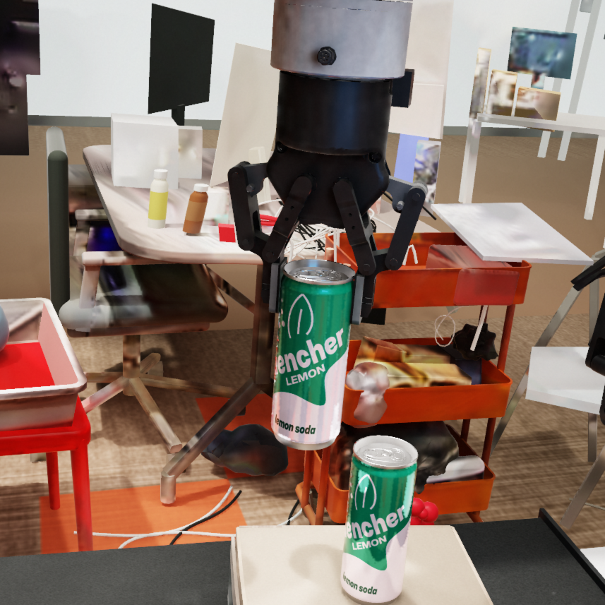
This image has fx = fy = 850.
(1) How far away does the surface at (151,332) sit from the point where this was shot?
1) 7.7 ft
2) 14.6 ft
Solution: 1
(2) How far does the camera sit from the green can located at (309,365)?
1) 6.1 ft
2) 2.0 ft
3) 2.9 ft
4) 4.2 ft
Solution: 2
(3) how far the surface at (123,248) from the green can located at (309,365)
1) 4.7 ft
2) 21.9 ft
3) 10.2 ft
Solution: 1
